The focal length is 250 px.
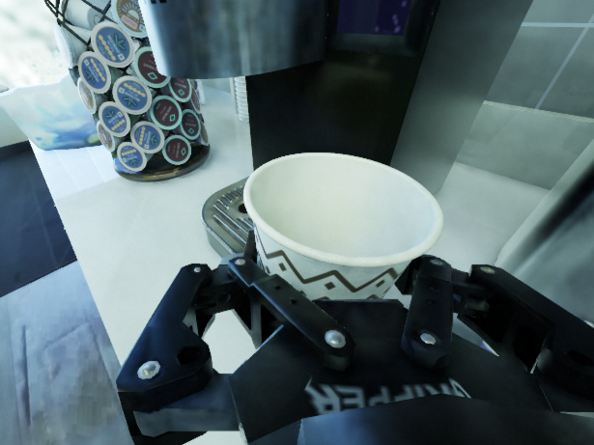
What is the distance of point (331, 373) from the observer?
6.9cm

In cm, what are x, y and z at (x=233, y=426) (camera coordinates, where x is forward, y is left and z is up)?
(6.6, 1.8, -5.4)

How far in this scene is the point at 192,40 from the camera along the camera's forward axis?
0.159 m

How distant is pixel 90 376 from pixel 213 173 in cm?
108.6

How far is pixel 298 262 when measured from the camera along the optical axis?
0.097 metres

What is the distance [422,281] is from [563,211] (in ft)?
0.673

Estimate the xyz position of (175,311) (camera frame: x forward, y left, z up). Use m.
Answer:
(0.082, 0.043, -0.030)

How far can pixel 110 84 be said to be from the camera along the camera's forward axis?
321mm

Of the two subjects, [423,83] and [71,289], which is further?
[71,289]

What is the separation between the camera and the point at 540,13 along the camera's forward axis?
1.249 feet

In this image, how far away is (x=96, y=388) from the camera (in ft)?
2.947

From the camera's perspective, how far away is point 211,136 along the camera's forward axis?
59.3 cm

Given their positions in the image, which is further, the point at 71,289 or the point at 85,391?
the point at 71,289

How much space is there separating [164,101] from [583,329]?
467mm

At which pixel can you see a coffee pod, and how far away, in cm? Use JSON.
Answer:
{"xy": [117, 124], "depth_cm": 35.6}

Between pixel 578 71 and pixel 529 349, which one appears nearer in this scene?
pixel 529 349

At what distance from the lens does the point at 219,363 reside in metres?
0.221
